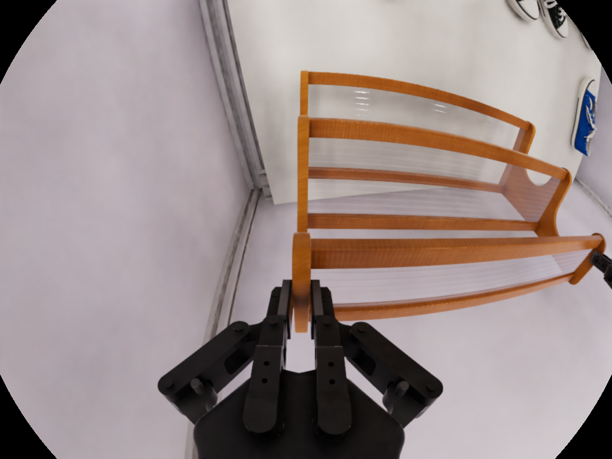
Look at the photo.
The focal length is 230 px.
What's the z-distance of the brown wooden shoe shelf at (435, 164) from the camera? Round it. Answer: 25 centimeters
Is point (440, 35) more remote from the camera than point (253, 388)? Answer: yep
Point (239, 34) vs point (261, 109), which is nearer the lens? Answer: point (239, 34)
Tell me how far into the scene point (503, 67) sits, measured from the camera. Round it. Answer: 29 centimeters
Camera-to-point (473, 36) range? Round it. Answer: 26 centimeters
